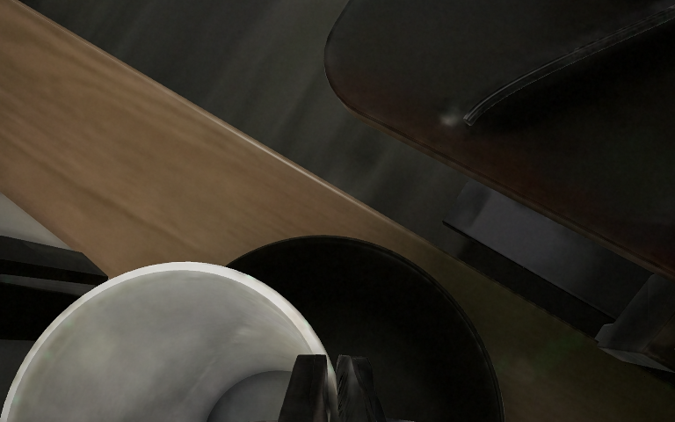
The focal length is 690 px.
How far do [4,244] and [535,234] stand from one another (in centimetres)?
67.0

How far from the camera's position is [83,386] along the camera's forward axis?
8.00 inches

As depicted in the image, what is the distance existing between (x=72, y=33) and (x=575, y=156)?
35.8 cm

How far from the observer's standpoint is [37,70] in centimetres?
46.6

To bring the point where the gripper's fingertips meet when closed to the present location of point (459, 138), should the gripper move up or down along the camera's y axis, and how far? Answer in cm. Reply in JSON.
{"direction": "up", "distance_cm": 7.0}

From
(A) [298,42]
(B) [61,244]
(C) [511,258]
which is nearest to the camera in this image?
(B) [61,244]

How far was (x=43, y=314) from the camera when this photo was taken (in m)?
0.343

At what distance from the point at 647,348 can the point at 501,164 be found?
92 millimetres

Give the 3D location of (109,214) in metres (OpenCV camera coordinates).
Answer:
(-0.144, 0.002, 0.433)

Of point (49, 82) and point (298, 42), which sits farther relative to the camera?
point (298, 42)

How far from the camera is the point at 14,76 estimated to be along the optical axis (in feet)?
1.537

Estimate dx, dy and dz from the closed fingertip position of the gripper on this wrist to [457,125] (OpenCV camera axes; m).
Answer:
(0.046, -0.075, 0.097)

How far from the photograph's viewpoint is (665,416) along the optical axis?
34.7 centimetres

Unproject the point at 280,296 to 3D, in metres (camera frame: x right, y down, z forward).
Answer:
(-0.015, 0.022, 0.176)

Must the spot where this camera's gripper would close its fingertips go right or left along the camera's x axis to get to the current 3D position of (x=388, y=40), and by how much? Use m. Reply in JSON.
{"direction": "right", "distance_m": 0.021}

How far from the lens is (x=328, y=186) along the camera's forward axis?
16.03 inches

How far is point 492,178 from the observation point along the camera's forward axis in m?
0.253

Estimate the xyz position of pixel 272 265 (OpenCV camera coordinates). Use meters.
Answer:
(-0.033, 0.028, 0.351)

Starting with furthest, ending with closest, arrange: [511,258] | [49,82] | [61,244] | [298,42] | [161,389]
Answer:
[298,42]
[511,258]
[49,82]
[61,244]
[161,389]

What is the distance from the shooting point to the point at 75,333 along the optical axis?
19.1 cm

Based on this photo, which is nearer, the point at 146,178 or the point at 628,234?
the point at 628,234

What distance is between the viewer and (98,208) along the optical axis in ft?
1.430

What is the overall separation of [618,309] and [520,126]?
0.644 m

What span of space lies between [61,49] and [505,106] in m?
0.332

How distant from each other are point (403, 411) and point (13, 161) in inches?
11.88

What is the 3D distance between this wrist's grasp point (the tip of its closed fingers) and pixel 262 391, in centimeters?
11.8

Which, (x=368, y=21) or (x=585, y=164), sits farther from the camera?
(x=368, y=21)
